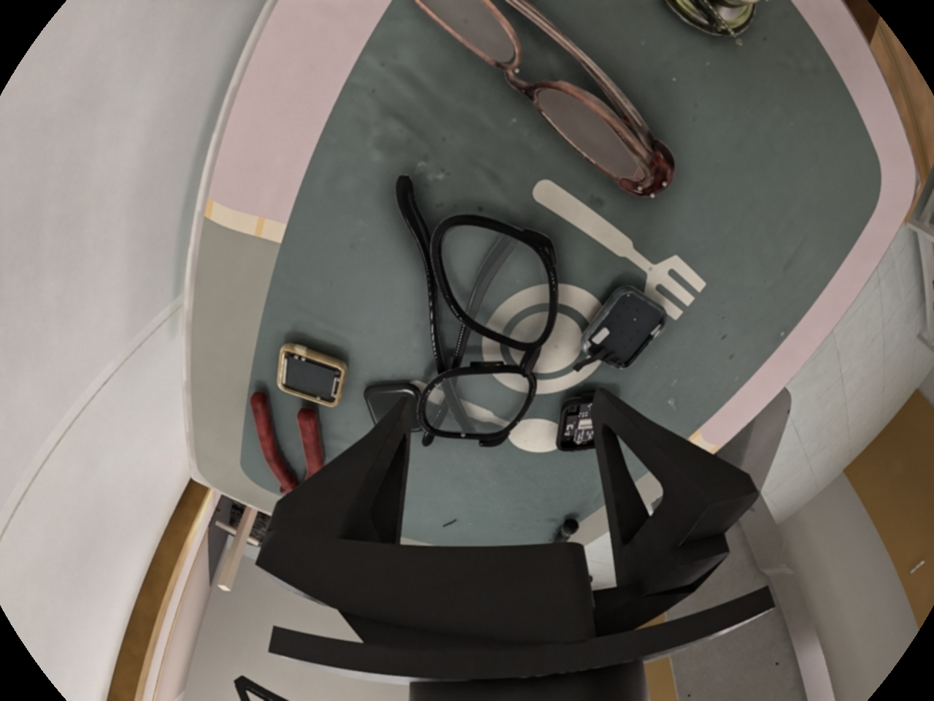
distance from camera to the red handled pliers at pixel 259,407 (cm): 21.0
the black glasses at pixel 492,258 vs the pink glasses at pixel 619,146 nearest fingers: black glasses
sideways move to the gold watch case at pixel 298,378 (cm; count right as positive): -11.5
the red handled pliers at pixel 259,407 side relative to gripper (left/right): left
